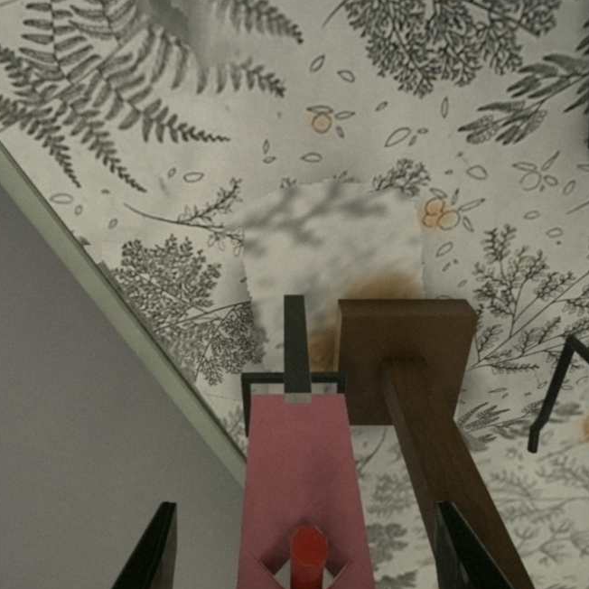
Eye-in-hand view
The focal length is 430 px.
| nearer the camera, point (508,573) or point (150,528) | point (150,528) |
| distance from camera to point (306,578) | 76 mm |
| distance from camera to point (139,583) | 66 mm |
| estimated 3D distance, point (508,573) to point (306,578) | 82 mm |
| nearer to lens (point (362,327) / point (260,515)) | point (260,515) |
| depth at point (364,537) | 89 mm |
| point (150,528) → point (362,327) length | 142 mm |
